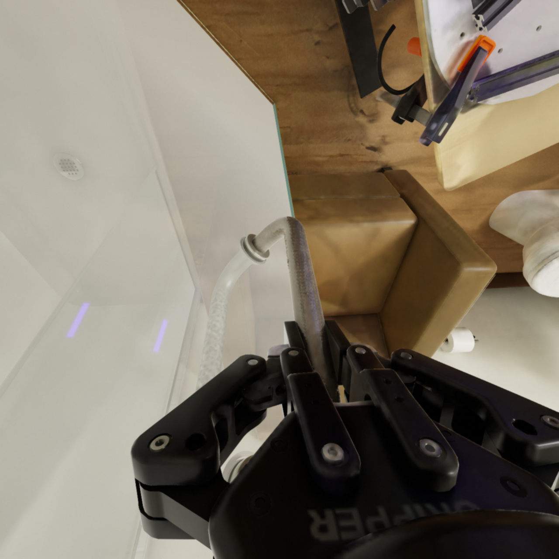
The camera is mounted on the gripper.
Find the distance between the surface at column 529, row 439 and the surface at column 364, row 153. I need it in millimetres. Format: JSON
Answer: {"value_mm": 1266}
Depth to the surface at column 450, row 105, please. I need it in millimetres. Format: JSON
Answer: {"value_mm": 333}
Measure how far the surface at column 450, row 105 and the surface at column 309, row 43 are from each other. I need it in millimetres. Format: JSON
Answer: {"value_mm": 810}
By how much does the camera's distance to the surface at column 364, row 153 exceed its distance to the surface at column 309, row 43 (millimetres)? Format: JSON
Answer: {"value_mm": 263}
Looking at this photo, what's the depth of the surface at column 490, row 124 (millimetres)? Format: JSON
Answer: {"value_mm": 391}
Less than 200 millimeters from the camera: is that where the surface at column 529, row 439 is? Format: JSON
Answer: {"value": true}
